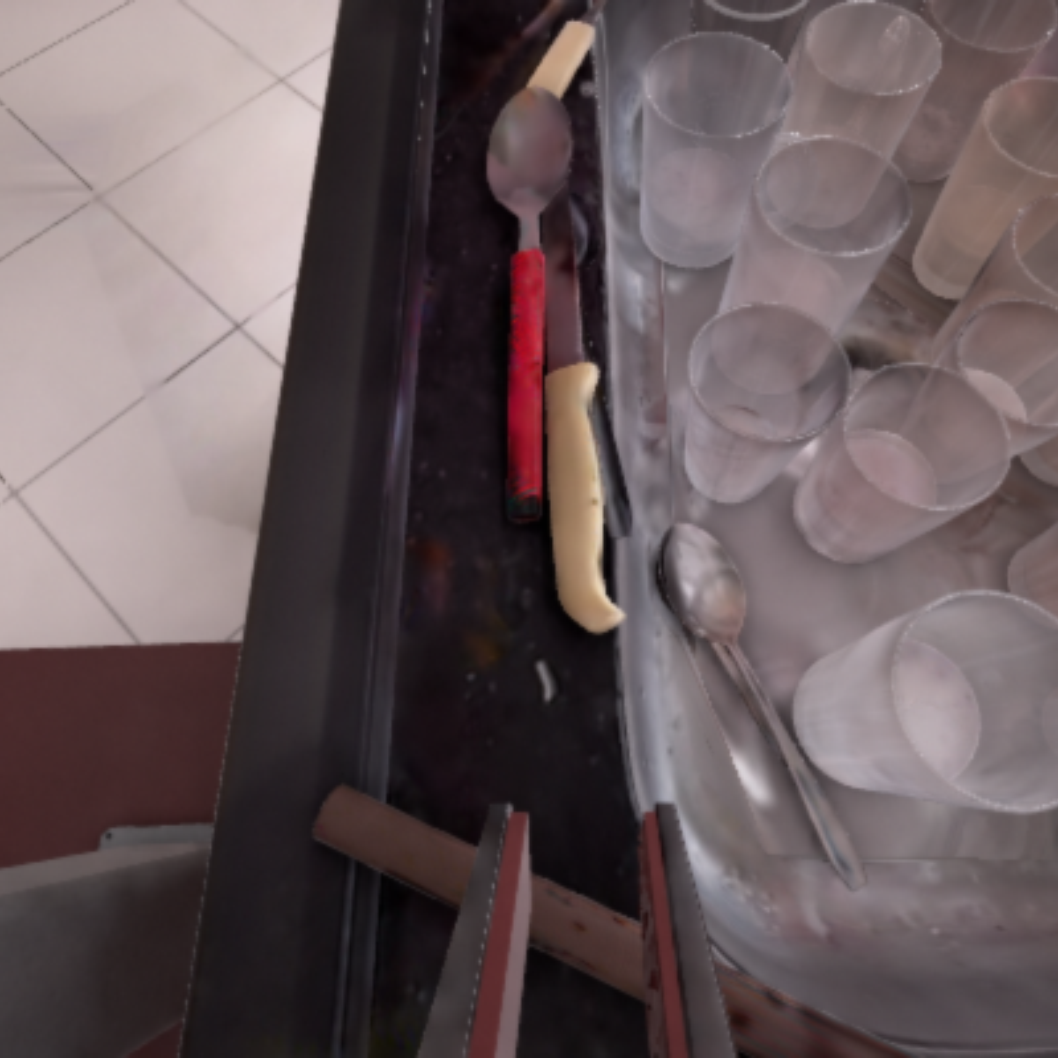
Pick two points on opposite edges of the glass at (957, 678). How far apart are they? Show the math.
Real span ≈ 7.2 cm
Endpoints: (940, 803), (970, 590)
Span in the image = sqrt((970 - 940)^2 + (803 - 590)^2) = 215 px
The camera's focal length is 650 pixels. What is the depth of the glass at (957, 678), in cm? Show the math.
Distance = focal length * real span / span in the image = 650 * 7.2 / 215 = 21.8 cm
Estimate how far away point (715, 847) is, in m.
0.301
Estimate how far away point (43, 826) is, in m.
0.707
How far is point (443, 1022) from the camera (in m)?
0.077
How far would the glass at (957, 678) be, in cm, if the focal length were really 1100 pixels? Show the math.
Distance = focal length * real span / span in the image = 1100 * 7.2 / 215 = 36.8 cm
